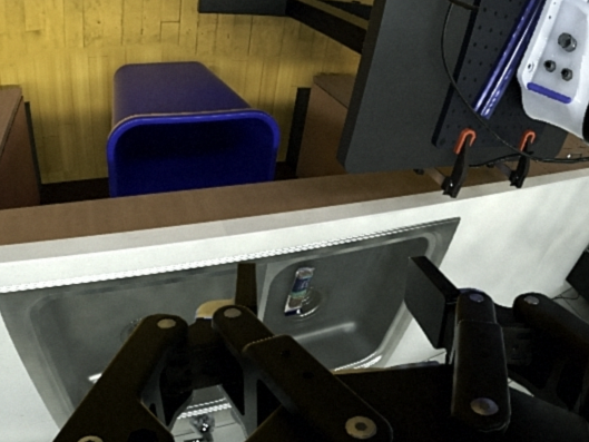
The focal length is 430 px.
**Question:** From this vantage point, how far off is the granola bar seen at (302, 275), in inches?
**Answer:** 35.3 inches.

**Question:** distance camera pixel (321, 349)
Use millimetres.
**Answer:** 1058 millimetres.

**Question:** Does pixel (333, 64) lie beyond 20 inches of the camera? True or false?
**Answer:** True.

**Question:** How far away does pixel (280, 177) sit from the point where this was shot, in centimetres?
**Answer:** 154.8 centimetres.

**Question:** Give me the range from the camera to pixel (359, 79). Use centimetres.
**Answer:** 50.6 centimetres.

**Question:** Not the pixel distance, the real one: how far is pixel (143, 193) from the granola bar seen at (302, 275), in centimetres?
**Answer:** 45.5 centimetres.

